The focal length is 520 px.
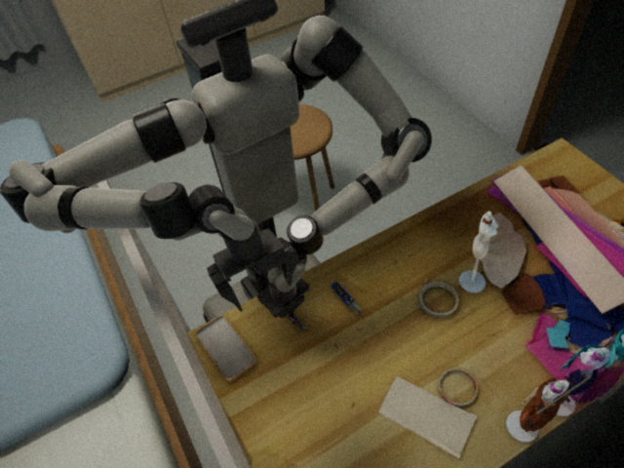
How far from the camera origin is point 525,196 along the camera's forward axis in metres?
1.357

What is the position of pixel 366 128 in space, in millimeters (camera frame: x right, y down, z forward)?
(284, -556, 2706)

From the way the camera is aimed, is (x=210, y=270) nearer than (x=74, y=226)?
No

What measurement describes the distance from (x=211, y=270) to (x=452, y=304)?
644 millimetres

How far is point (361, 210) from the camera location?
40.92 inches

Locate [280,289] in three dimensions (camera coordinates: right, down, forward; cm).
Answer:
(-6.5, 11.4, 106.5)

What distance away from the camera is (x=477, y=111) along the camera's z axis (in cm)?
267.8

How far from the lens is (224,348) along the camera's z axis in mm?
1177

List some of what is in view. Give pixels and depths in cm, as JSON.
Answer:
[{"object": "white tape roll", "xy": [429, 312], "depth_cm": 119.9}, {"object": "white mannequin", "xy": [486, 231], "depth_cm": 104.9}, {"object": "white paper sheet", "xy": [427, 408], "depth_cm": 107.6}]

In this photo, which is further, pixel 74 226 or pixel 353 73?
pixel 353 73

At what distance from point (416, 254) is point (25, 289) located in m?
1.197

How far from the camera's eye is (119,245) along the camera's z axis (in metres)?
2.338

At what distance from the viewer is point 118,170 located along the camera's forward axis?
87.3cm

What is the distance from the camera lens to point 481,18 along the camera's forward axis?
7.755 feet

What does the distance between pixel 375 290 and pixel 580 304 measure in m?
0.467

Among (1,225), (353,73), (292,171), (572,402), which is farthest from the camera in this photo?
(1,225)

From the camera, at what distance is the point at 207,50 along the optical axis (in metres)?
1.069

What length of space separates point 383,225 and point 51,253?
1.332 meters
